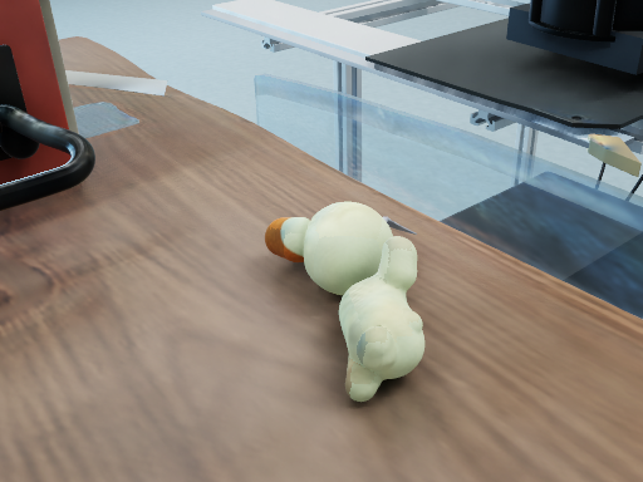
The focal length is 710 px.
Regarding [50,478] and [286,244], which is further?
[286,244]

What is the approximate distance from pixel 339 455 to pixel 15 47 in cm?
20.5

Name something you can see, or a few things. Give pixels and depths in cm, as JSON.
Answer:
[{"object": "pale yellow plush toy", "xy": [357, 240], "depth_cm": 22.5}]

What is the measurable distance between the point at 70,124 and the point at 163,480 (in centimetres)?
19.4

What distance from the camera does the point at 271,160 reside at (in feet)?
1.113

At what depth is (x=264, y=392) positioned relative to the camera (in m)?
0.203

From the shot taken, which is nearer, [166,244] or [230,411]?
[230,411]

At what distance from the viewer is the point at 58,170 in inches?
9.67

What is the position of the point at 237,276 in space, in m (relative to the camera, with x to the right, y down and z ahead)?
(-0.030, 0.013, 0.254)

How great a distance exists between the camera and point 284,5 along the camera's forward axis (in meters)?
0.571

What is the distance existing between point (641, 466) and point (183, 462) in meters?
0.114

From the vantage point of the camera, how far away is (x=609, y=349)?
214 millimetres

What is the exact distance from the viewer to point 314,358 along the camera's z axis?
0.215 meters

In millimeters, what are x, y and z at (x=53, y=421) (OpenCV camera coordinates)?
(-73, 49, 196)

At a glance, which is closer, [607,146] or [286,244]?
[286,244]

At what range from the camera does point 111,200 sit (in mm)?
308

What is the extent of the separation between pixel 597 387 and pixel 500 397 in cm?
2.8

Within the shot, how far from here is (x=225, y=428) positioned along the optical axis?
19.1 centimetres
